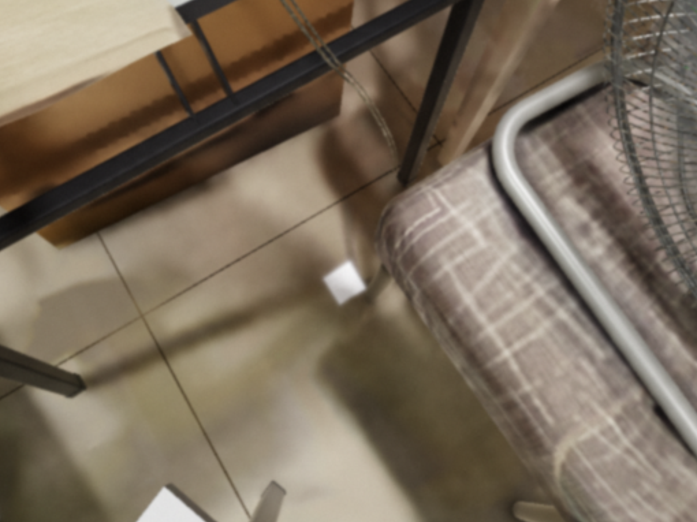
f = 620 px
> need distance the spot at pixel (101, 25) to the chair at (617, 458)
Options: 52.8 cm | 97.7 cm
52.8 cm
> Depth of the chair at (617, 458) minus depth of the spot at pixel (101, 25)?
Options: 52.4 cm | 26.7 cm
26.7 cm
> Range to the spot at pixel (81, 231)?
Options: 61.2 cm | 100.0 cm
100.0 cm
